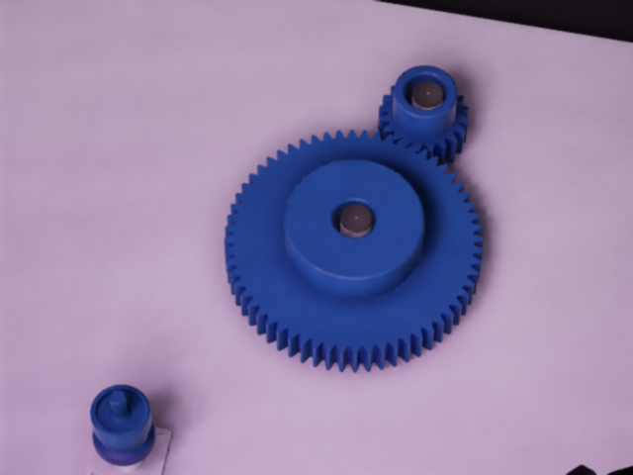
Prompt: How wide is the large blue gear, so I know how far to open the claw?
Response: 2.4 in

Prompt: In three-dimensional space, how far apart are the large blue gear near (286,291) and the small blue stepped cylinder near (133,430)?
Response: 2.3 in

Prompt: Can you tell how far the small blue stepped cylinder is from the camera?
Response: 22.0 in

